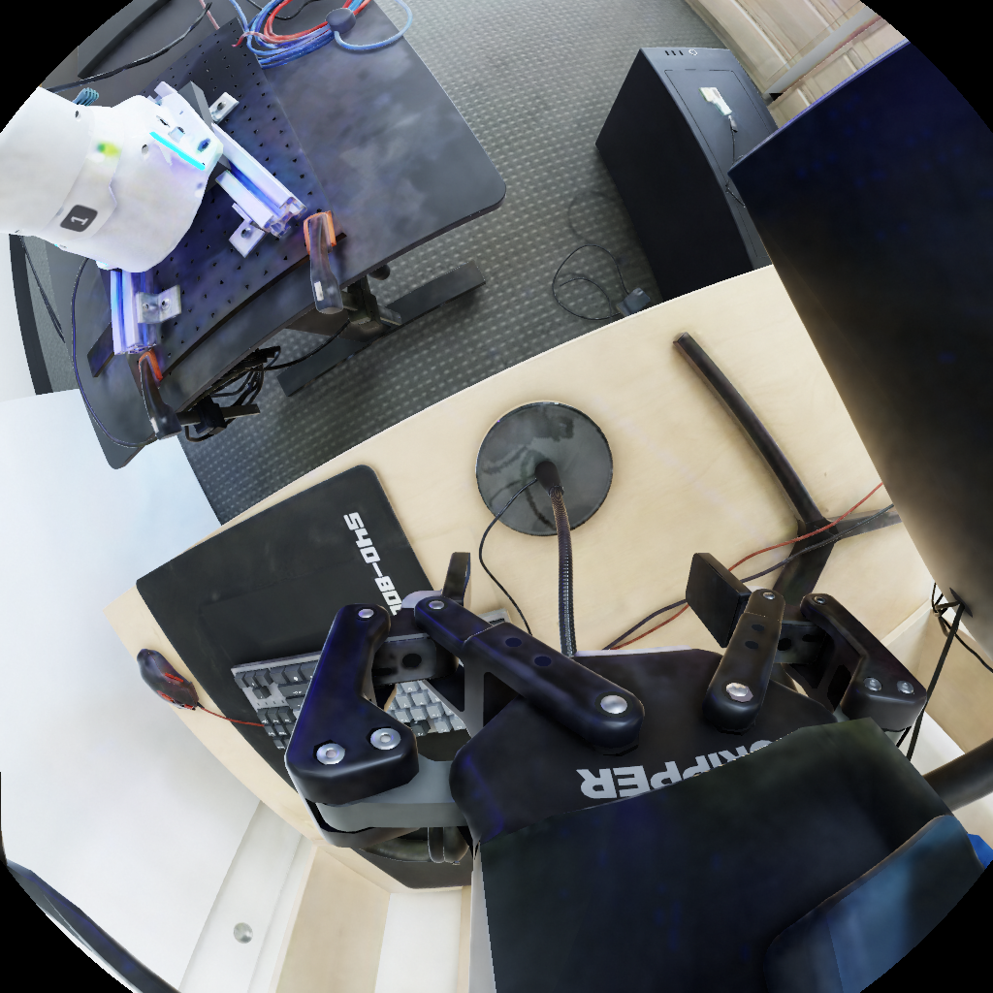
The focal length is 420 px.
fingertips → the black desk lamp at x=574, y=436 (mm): 198
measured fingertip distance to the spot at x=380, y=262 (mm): 345
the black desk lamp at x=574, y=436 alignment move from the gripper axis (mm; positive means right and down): [32, -25]
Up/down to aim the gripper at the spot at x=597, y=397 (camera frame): up
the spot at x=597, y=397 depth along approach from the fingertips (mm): 216
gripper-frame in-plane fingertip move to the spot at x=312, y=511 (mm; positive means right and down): [-213, 47]
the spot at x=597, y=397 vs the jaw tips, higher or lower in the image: higher
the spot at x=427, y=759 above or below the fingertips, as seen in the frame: below
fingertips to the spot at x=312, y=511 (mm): 304
